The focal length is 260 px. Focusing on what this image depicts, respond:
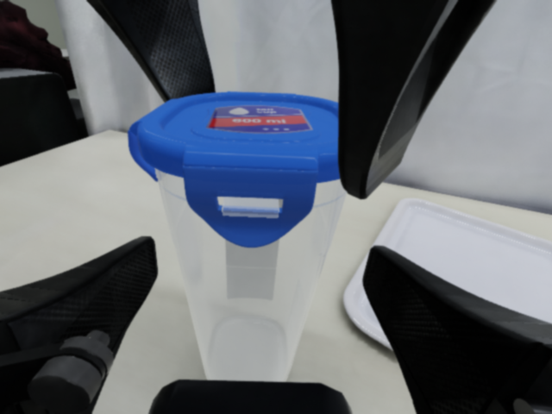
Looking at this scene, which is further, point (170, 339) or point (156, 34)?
point (170, 339)

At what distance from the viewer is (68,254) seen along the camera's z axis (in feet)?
0.829

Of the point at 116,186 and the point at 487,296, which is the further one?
the point at 116,186

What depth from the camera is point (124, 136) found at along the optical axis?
0.540 meters

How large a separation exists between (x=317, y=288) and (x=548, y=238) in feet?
1.082

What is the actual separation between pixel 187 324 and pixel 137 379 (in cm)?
4.7

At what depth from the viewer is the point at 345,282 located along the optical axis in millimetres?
258

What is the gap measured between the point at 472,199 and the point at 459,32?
18.07 inches

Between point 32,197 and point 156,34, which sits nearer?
point 156,34

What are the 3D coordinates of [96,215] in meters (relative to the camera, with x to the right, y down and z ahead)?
(-0.227, 0.011, 0.310)

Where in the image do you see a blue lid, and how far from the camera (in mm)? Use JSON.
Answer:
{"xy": [249, 153], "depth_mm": 64}

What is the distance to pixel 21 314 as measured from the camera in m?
0.052

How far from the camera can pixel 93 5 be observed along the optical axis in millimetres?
92

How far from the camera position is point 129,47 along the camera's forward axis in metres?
0.099

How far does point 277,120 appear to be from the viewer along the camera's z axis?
0.096 metres

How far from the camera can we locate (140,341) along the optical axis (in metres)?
0.190

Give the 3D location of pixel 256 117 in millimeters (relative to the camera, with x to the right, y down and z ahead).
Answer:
(-8, -34, 97)

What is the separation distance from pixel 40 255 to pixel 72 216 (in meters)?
0.067
